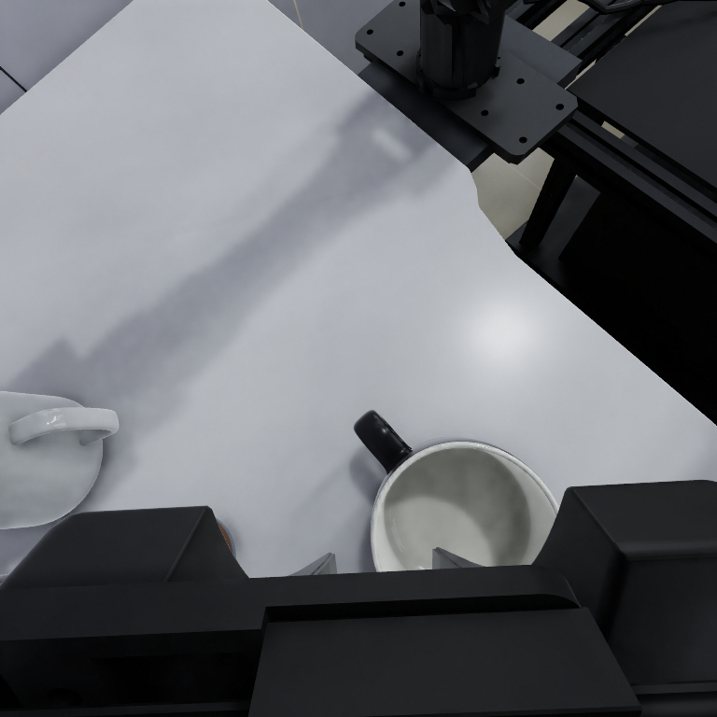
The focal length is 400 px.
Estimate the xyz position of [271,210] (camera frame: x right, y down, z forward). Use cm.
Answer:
(-7.2, -12.3, 33.4)

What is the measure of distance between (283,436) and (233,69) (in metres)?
0.346

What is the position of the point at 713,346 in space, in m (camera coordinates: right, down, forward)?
(0.556, -0.018, 0.631)

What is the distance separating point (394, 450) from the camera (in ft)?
0.650

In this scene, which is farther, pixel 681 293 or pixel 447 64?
pixel 681 293

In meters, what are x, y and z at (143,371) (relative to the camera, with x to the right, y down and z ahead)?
(-0.170, 0.010, 0.318)

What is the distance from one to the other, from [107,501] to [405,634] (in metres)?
0.332

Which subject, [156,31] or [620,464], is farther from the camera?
[156,31]

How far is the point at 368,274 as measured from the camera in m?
0.306

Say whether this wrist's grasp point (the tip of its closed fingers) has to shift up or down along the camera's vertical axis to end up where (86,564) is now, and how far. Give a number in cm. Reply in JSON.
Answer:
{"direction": "up", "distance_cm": 5.3}

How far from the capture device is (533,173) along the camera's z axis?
1.120 metres

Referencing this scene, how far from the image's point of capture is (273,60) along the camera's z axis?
37.4cm

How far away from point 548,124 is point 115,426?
390 millimetres

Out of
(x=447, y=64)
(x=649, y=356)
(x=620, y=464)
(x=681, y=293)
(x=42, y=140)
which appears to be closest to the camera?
(x=620, y=464)

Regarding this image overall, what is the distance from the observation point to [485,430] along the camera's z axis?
26.5 centimetres

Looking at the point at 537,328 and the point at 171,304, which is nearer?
the point at 537,328

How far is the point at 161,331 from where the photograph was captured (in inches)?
12.75

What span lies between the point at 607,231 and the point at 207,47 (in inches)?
23.78

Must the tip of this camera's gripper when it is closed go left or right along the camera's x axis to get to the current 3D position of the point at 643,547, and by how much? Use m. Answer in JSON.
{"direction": "right", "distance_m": 0.019}

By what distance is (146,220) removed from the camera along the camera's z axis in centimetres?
35.3

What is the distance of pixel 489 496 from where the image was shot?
0.250 m

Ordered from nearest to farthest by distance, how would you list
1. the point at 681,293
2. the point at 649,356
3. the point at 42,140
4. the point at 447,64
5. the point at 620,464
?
the point at 620,464, the point at 447,64, the point at 42,140, the point at 681,293, the point at 649,356

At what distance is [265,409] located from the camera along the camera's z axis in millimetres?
294

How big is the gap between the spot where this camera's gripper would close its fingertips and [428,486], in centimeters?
11.3

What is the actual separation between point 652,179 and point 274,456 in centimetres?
40.2

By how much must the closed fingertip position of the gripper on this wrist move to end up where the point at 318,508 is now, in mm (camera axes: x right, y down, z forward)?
(-36, 26, 121)

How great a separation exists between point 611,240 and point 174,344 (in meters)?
0.665
